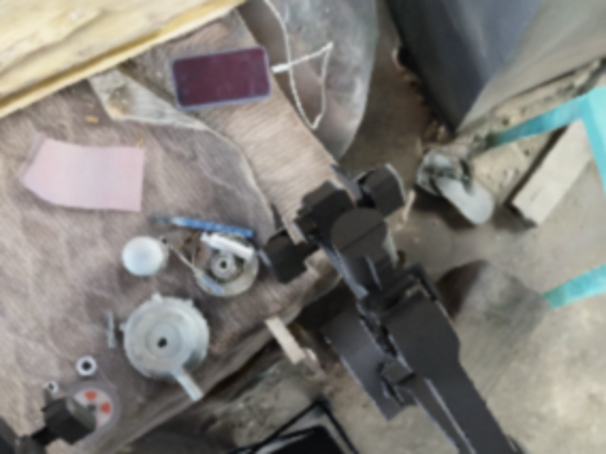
Estimate the pink sheet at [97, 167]'s real width, not how big it looks in the image. Report lengths in millimeters. Reply in plain English.
Answer: The real-world width of the pink sheet is close to 97mm.
Tell me how long the pink sheet is, end to end. Report lengths in millimeters. Reply in plain English.
Answer: Judging from the image, the pink sheet is about 185mm long.
